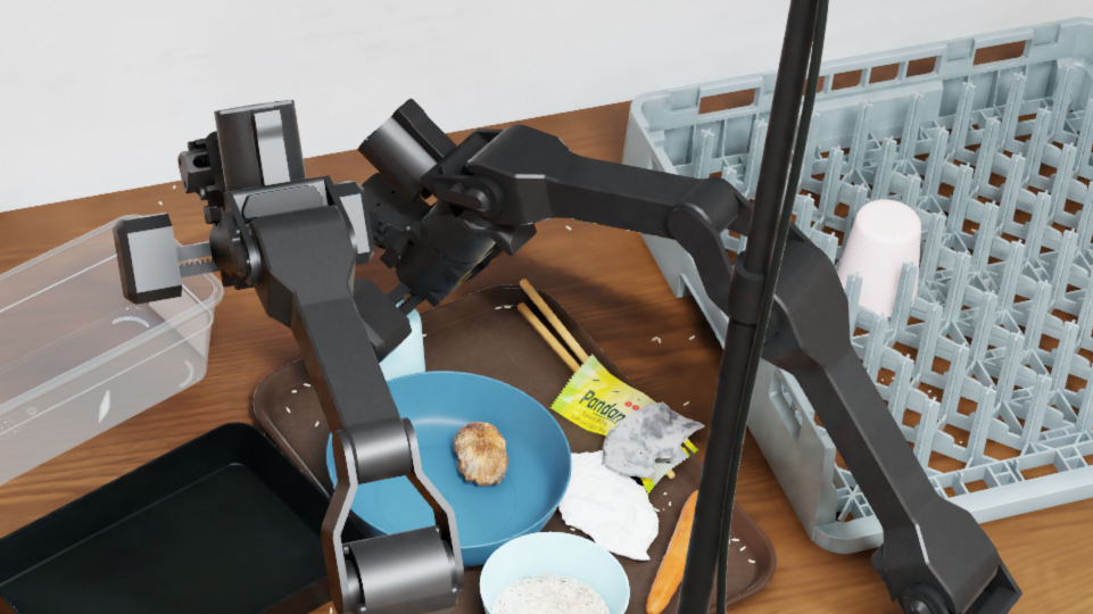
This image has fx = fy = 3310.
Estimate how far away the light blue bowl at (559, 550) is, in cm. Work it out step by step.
Actual size ≈ 11.7 cm
Edge pixels: (482, 600), (628, 600)
Apparent size = 628 - 482 = 146 px
Depth = focal length · actual size / apparent size = 3310 · 11.7 / 146 = 265.3 cm
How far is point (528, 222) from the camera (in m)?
2.566
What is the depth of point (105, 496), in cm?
266.8
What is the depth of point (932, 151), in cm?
304.3
